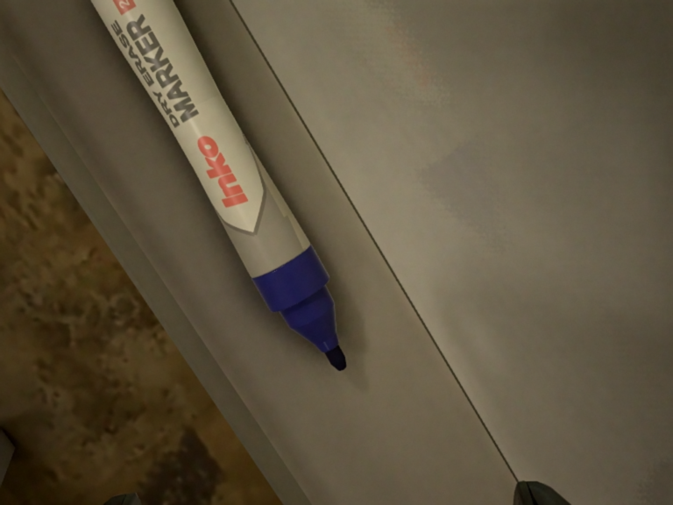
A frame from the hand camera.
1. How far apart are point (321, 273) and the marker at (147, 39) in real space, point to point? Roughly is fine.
about 7 centimeters
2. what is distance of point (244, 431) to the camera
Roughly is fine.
about 19 centimeters
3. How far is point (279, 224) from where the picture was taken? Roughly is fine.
about 18 centimeters
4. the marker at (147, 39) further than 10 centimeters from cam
yes
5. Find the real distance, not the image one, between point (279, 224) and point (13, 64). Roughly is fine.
about 7 centimeters
